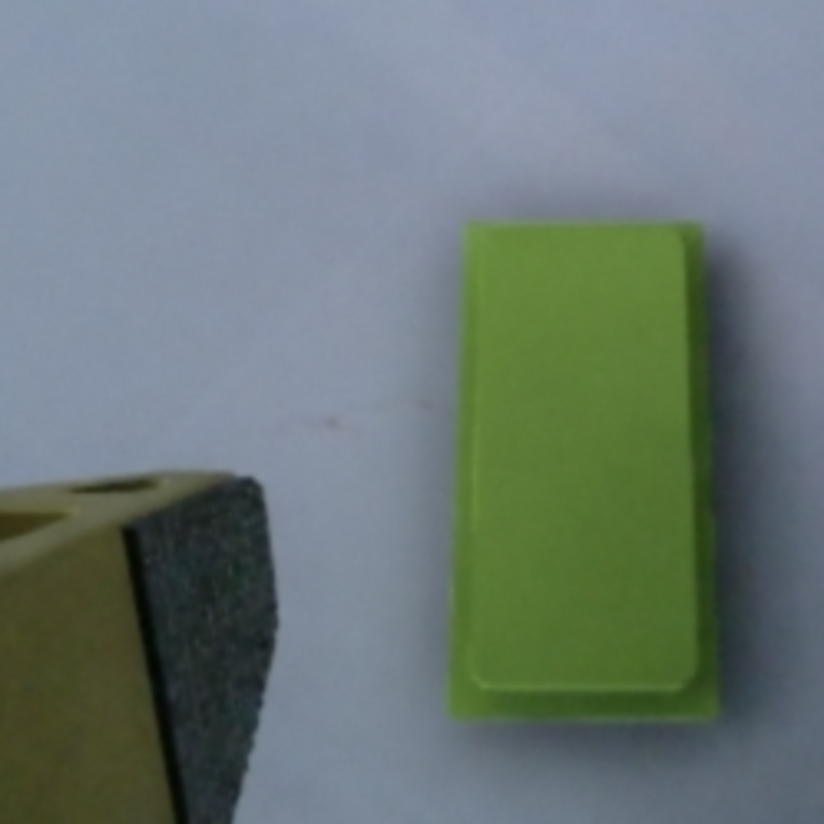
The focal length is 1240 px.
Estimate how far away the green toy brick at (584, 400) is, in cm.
15.4
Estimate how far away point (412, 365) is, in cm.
16.9
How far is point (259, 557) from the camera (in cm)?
9.2
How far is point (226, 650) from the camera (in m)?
0.085
